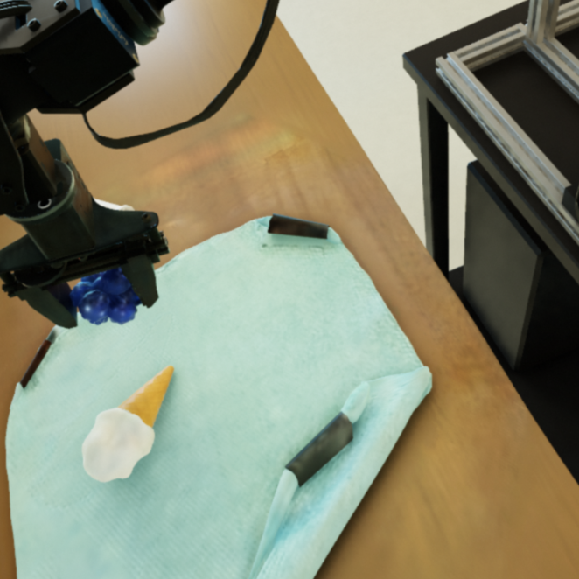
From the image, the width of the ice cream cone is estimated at thirty-four millimetres.
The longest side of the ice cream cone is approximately seventy-eight millimetres.
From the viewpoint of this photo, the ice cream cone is three hundred eighty-one millimetres away.
